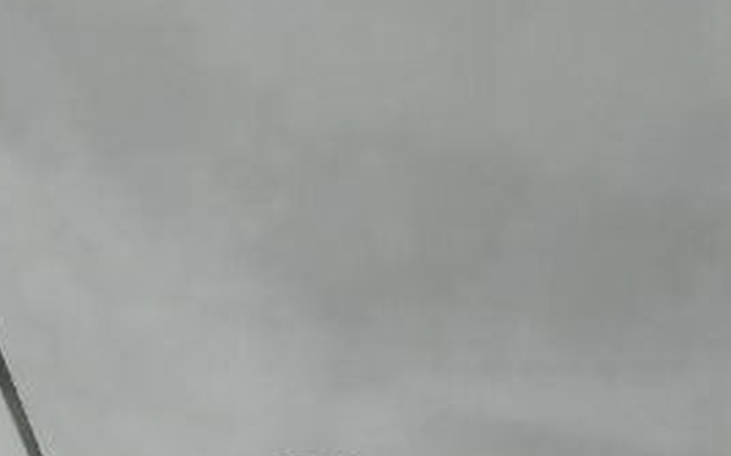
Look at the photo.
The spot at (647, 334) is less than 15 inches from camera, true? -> yes
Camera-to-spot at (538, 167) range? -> 5.3 inches
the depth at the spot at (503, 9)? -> 4.6 inches
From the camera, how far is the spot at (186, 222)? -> 6.2 inches
